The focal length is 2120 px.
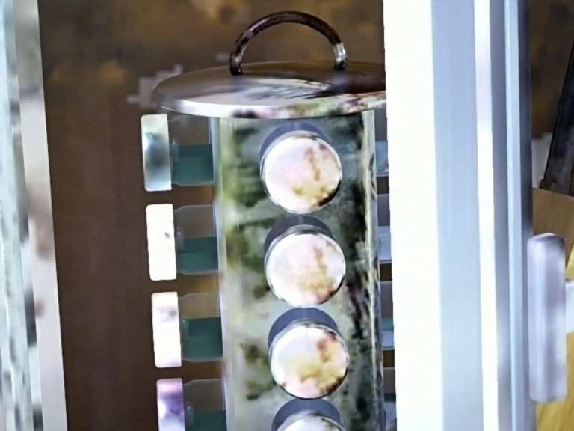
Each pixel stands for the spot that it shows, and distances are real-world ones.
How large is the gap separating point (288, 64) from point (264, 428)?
22.5 centimetres

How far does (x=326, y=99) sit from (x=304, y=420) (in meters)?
0.189

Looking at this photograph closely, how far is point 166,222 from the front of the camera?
4.231 feet

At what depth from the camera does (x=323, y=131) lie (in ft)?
4.110

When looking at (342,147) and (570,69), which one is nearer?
(342,147)

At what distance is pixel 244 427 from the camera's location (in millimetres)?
1291

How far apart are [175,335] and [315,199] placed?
0.471 ft

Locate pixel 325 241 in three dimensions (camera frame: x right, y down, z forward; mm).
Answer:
(22, 15, 1224)

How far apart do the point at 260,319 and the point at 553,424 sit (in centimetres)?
28.2

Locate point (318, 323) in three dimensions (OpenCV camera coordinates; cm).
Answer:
(1.8, 6.3, 124.0)

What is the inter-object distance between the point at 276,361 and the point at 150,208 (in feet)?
0.437

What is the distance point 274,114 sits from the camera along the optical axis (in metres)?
1.215

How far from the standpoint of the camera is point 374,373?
1.292 meters

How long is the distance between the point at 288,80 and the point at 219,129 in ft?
0.168

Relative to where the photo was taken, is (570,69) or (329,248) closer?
(329,248)

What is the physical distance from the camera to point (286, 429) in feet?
4.096

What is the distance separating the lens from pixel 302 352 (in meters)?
1.238

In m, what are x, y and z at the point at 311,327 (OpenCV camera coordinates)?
(0.014, 0.065, 1.236)

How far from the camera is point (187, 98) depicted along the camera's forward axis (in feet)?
4.086

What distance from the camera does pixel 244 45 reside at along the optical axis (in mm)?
1285

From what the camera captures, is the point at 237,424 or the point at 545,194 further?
the point at 545,194
